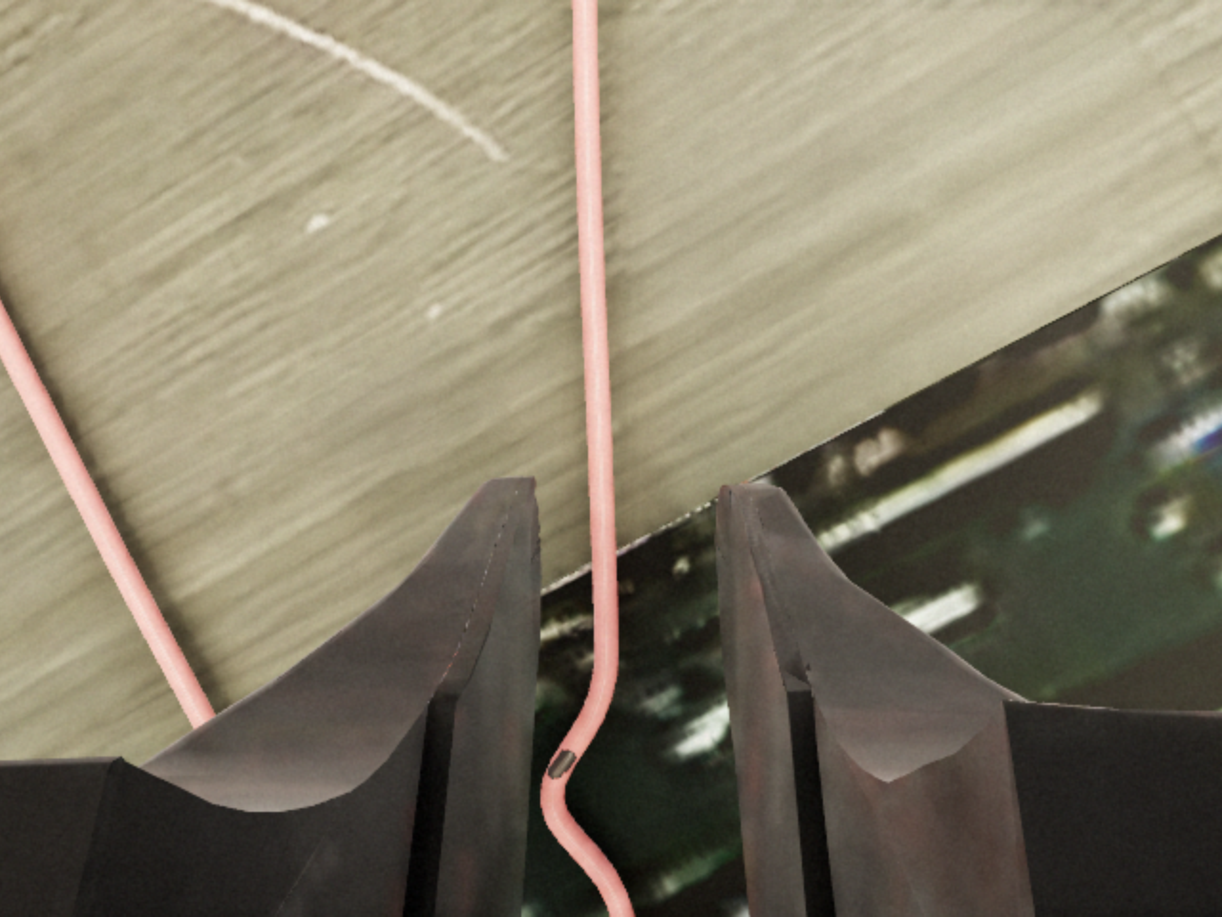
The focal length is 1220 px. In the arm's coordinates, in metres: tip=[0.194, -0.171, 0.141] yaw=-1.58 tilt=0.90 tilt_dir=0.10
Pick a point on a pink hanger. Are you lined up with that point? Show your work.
Pink hanger: at (604, 447)
Going straight down, the gripper lands at: (672, 437)
Gap right in the picture ~ -0.010 m
Gap up in the picture ~ -0.001 m
Picture right, in the arm's axes = (cos(yaw), sin(yaw)) = (cos(-1.58), sin(-1.58)) = (-0.009, -1.000)
Picture up, in the arm's axes = (-sin(yaw), cos(yaw)) = (1.000, -0.009)
Move = gap right * picture right + gap up * picture up = -0.010 * (-0.009, -1.000) + (-0.001) * (1.000, -0.009) = (-0.001, 0.010) m
New position = tip + move = (0.194, -0.171) + (-0.001, 0.010) = (0.193, -0.161) m
Distance to move = sqrt((-0.001)**2 + 0.010**2) = 0.010 m
Lined up (within 0.02 m)? 0.010 < 0.02, so yes
